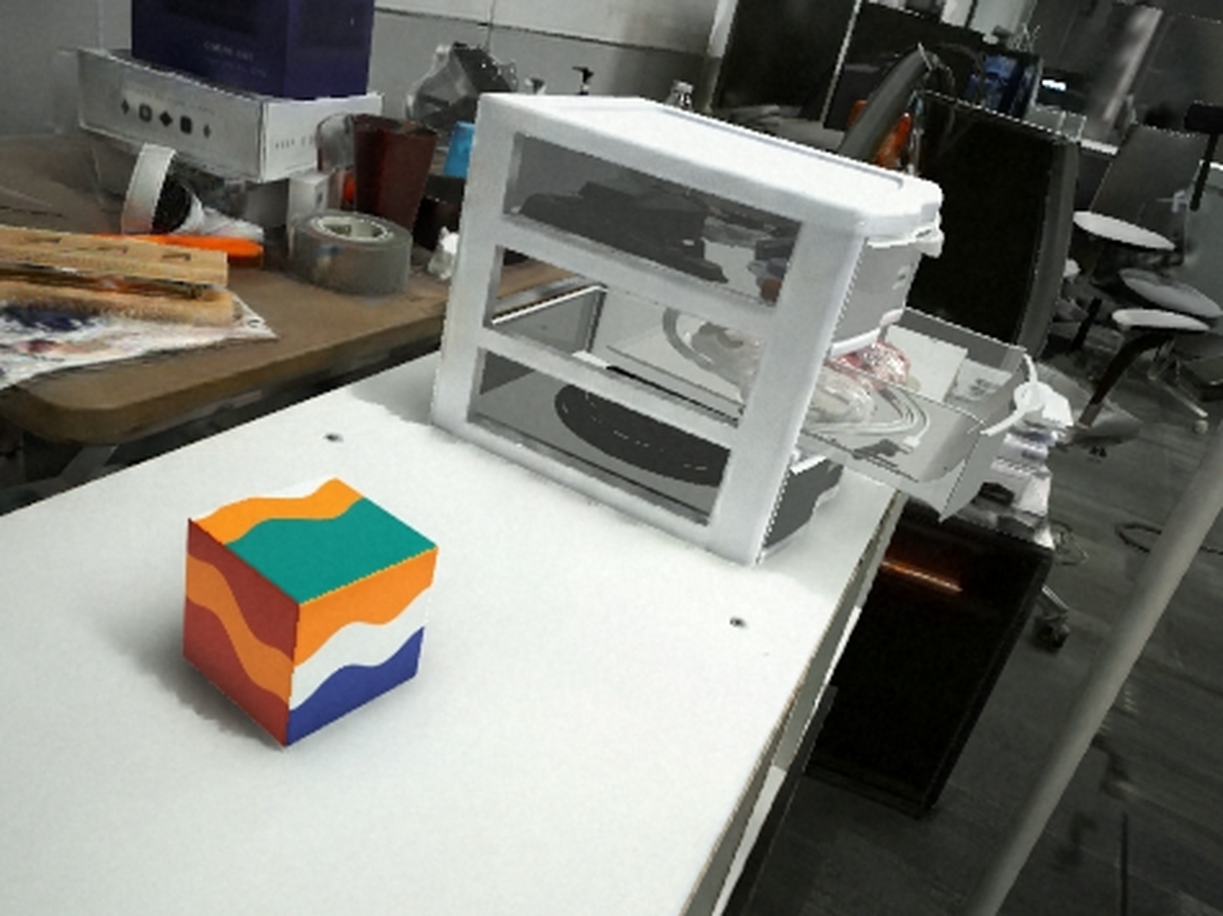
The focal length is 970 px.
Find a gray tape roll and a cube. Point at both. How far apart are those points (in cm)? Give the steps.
Gray tape roll: pixel (326, 243), depth ≈ 88.9 cm
Cube: pixel (310, 581), depth ≈ 29.1 cm
Difference across the image ≈ 28.9 cm
Depth difference = 88.9 − 29.1 = 59.8 cm
Distance = √(difference across the image² + depth difference²) = √(28.9² + 59.8²) = 66.4 cm
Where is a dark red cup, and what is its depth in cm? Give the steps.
Pixel: (385, 166)
Edge pixels: (353, 159), (425, 180)
Size in the image = √((425 − 353)² + (180 − 159)²) = 75 px
True size ≈ 7.5 cm
Distance from the camera = focal length × true size / size in the image = 970 × 7.5 / 75 = 97.0 cm
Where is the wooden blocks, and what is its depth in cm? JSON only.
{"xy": [127, 259], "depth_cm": 74.0}
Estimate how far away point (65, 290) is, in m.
0.732
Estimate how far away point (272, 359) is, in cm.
74.1
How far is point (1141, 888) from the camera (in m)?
1.548
